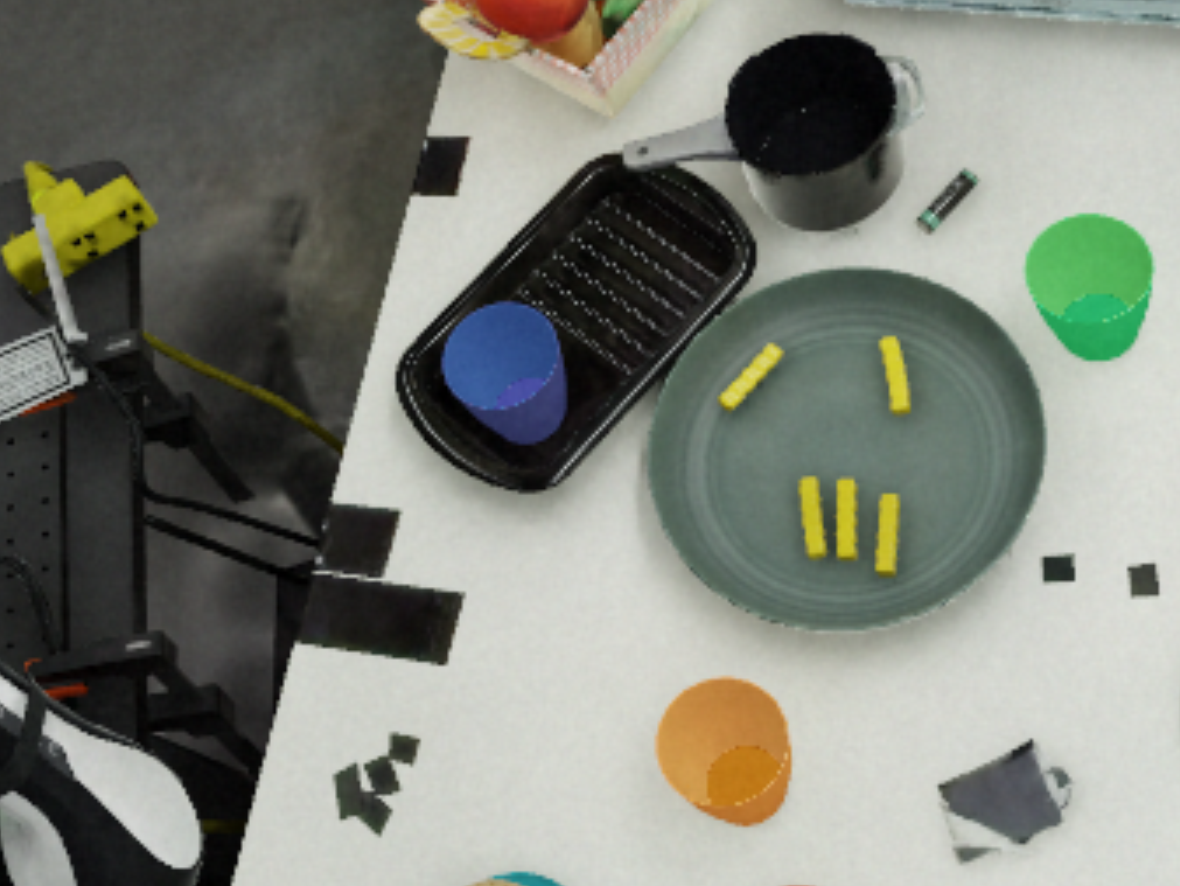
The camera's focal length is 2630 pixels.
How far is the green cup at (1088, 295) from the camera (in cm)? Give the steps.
Actual span ~ 9.2 cm
Edges: (1088, 214), (1088, 360)
Span in pixels = 360 - 214 = 146 px
Depth = focal length * actual span / span in pixels = 2630 * 9.2 / 146 = 165.7 cm
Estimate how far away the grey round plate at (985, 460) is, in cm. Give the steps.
Actual span ~ 25.0 cm
Edges: (648, 450), (1046, 450)
Span in pixels = 1046 - 648 = 398 px
Depth = focal length * actual span / span in pixels = 2630 * 25.0 / 398 = 165.2 cm
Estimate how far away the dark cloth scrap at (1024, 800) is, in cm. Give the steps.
Actual span ~ 7.6 cm
Edges: (952, 835), (1071, 779)
Span in pixels = sqrt((1071 - 952)**2 + (835 - 779)**2) = 132 px
Depth = focal length * actual span / span in pixels = 2630 * 7.6 / 132 = 151.4 cm
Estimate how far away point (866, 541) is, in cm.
164.0
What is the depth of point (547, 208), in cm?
180.8
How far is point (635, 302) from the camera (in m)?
1.781
